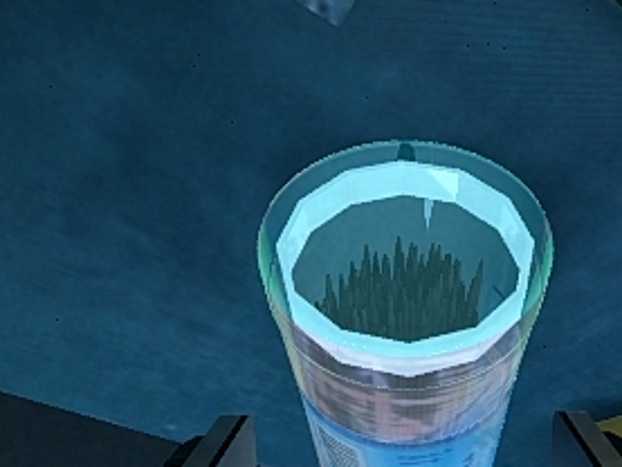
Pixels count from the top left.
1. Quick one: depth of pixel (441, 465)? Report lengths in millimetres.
Roughly 130 millimetres
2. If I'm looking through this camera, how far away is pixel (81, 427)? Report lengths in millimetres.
Roughly 328 millimetres
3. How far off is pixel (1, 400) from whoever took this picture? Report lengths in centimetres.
Roughly 31.7 centimetres
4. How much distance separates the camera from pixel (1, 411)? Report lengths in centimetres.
Roughly 31.4 centimetres
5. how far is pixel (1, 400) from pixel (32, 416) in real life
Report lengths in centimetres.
Roughly 1.5 centimetres
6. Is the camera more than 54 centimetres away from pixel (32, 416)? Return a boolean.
False
